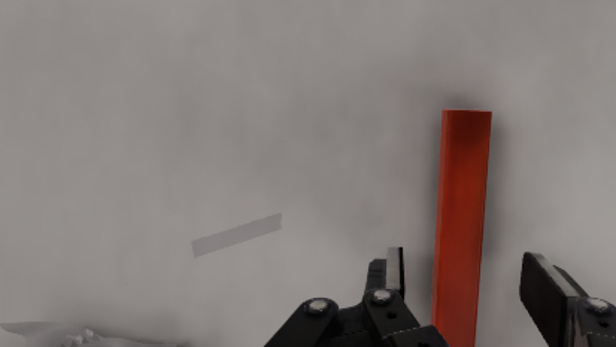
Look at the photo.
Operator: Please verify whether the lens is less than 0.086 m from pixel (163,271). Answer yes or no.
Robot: no
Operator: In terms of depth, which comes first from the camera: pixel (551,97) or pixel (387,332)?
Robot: pixel (387,332)
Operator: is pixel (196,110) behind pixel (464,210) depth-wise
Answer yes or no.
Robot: yes
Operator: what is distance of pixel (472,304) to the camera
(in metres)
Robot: 0.148 m
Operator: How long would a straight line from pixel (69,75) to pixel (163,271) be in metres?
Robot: 0.098 m
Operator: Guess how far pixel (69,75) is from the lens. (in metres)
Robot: 0.191 m
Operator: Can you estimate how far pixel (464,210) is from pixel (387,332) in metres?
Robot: 0.067 m
